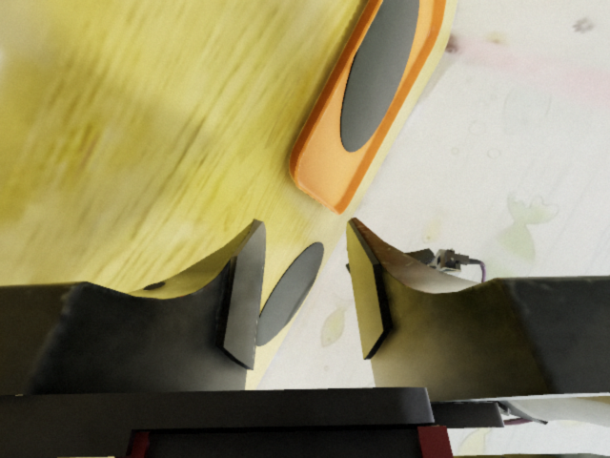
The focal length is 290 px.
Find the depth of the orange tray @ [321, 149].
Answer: about 29.0 cm
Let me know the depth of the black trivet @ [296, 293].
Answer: about 47.4 cm
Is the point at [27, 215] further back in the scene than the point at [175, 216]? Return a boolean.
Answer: false
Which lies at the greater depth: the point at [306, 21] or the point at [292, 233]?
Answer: the point at [292, 233]
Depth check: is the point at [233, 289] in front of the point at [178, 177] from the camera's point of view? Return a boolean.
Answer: true
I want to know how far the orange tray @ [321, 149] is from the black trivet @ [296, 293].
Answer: about 26.2 cm
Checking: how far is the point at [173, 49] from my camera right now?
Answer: about 12.2 cm
